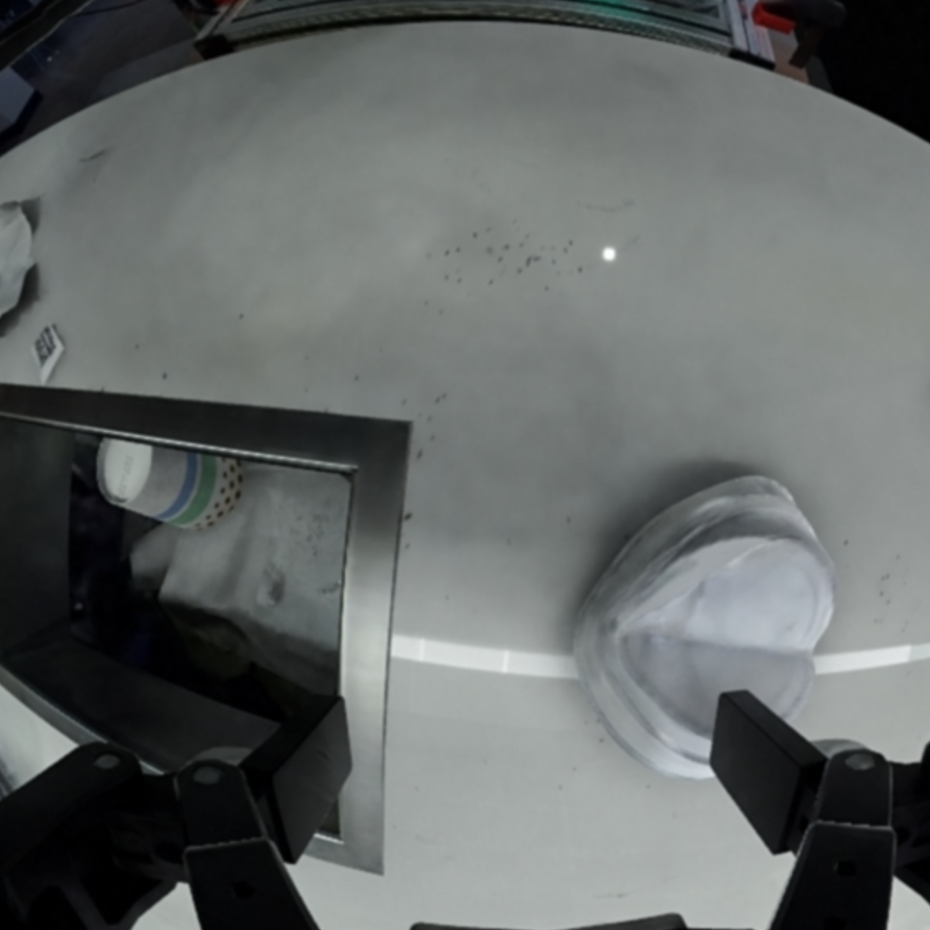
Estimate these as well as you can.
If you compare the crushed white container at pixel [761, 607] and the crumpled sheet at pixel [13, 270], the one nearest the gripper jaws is the crushed white container.
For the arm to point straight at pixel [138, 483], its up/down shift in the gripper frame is 2.2 inches up.
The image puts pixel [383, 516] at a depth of 5.7 inches.
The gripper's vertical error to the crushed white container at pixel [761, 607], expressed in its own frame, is 0.8 inches up.
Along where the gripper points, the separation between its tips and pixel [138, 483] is 4.9 inches.
